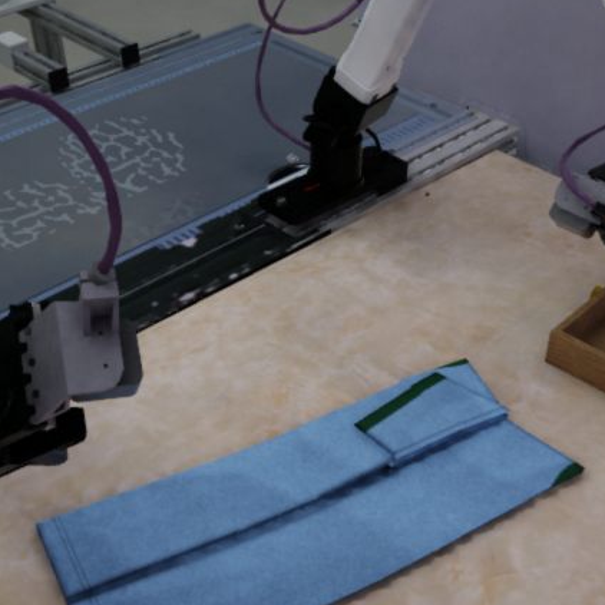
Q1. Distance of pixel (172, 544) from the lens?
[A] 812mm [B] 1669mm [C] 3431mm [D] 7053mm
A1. [A] 812mm

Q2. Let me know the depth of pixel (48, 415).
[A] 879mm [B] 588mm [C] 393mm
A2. [B] 588mm

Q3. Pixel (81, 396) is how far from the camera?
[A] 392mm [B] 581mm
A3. [B] 581mm

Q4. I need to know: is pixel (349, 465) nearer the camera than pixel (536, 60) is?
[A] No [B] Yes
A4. [B] Yes

